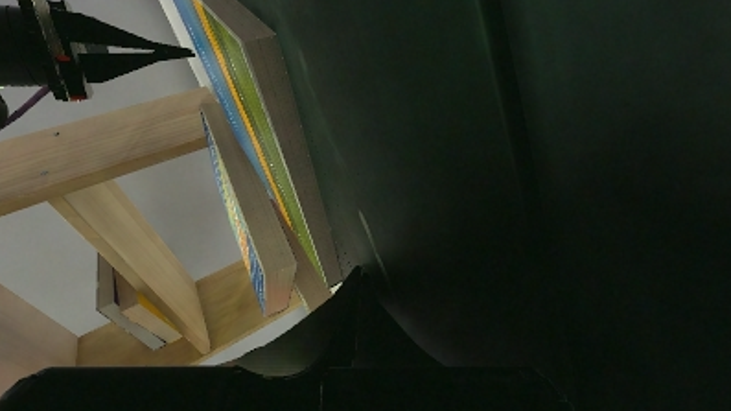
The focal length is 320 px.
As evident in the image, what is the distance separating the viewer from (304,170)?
0.455ft

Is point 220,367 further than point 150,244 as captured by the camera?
No

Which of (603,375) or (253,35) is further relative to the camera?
(253,35)

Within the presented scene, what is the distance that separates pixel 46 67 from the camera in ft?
0.866

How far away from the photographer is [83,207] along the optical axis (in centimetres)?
41.1

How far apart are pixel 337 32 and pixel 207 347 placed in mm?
674

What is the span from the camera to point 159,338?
52.7 cm

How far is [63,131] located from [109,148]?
0.121m

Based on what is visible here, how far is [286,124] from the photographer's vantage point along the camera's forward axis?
122 mm

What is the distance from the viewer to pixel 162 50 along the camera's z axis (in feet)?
0.935

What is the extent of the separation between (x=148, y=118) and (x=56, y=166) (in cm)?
12.2

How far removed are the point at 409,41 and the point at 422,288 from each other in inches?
2.28

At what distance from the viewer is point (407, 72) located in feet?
0.158

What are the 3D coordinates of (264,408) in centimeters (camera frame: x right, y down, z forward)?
(-1.0, 2.1, 3.4)

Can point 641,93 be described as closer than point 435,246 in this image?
Yes

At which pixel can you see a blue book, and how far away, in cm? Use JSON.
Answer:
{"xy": [278, 262], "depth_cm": 27.3}

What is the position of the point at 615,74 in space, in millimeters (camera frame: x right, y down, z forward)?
(21, -11, 26)

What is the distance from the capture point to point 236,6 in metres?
0.127
